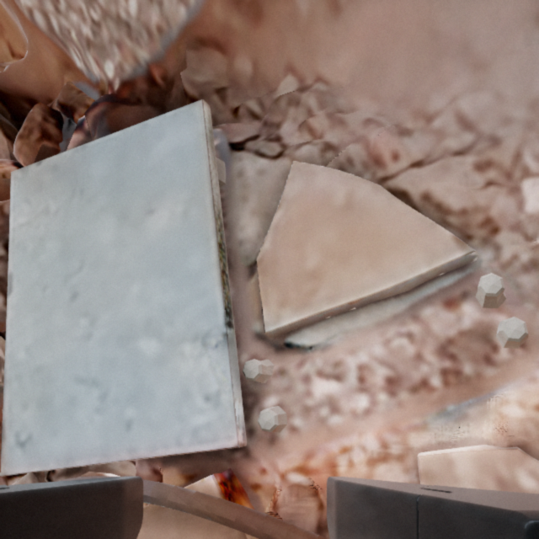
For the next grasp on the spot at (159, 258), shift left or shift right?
Pretty sure it's left.
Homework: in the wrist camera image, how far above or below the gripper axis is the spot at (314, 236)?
Go 6.5cm up.
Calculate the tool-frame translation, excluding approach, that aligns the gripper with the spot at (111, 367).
The gripper should go 5.1cm left and 1.7cm up.
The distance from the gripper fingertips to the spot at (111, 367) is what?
Around 8.6cm to the spot at (111, 367).
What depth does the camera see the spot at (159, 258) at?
17.5cm.
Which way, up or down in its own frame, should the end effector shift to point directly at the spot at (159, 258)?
Move up.
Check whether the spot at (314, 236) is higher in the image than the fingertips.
Yes.
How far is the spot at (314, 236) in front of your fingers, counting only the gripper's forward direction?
5.8cm ahead.
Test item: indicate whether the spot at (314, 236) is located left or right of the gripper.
My answer: right.
